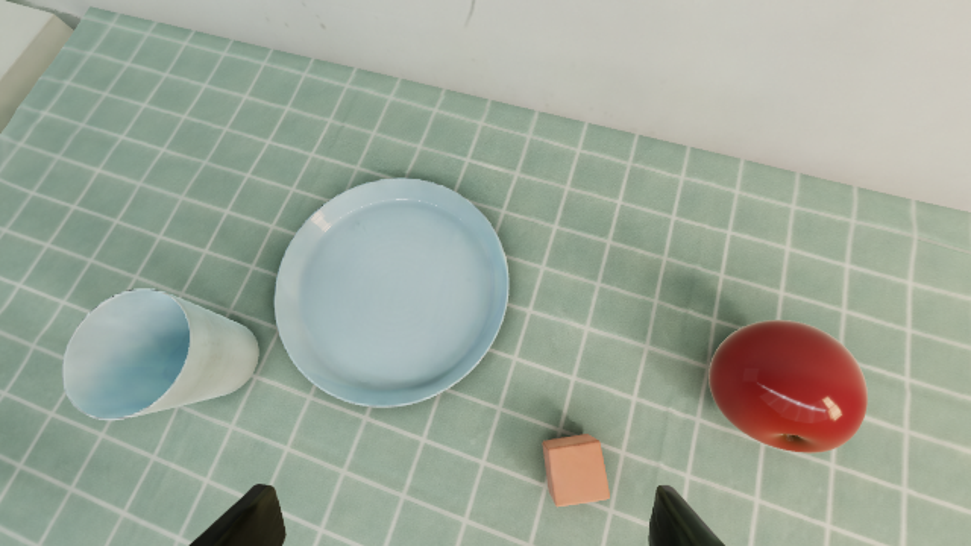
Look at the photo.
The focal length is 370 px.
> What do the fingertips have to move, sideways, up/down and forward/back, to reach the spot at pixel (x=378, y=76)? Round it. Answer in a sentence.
Reaching the spot at pixel (x=378, y=76) means the fingers travel 10 cm left, 15 cm up and 34 cm forward.
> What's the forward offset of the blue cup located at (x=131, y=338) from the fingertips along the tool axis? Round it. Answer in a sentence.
In the pointing direction, the distance still to close between the jaws and the blue cup located at (x=131, y=338) is 14 cm.
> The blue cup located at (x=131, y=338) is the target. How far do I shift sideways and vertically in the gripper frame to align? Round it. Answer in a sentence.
To line the gripper up with the blue cup located at (x=131, y=338) in its own frame, it should move 23 cm left and 3 cm down.
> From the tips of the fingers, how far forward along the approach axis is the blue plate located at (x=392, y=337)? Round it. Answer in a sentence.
The forward distance from the fingertips along the gripper's pointing direction to the blue plate located at (x=392, y=337) is 18 cm.
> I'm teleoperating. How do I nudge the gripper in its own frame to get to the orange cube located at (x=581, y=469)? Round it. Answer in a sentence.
Measured from the fingertips in the gripper's own frame, the orange cube located at (x=581, y=469) lies 7 cm right, 10 cm down and 10 cm forward.
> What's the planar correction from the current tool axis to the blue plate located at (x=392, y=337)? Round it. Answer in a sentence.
To line the gripper up with the blue plate located at (x=392, y=337) in its own frame, it should move 7 cm left and 5 cm down.
